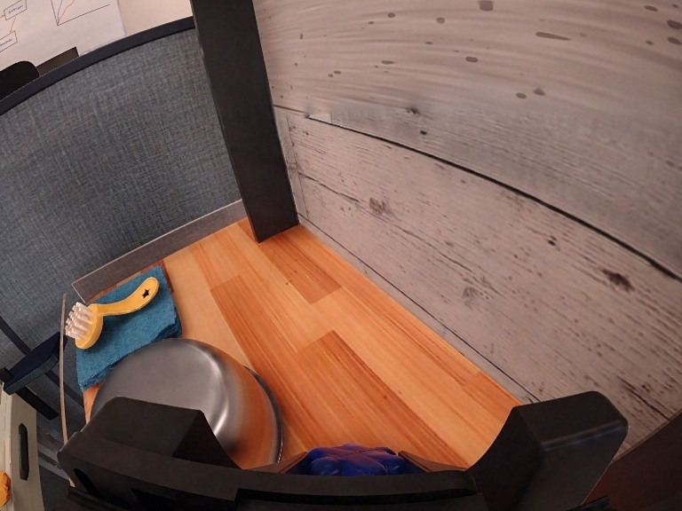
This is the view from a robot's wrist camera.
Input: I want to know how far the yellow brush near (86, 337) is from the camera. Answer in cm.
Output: 21.5 cm.
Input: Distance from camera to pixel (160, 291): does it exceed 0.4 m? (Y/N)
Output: N.
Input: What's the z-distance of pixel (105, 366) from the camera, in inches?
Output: 8.0 in.
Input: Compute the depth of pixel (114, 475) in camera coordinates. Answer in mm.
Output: 30 mm.
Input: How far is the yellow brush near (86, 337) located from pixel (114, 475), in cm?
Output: 26.0 cm.
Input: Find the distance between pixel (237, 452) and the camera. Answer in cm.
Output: 13.0 cm.
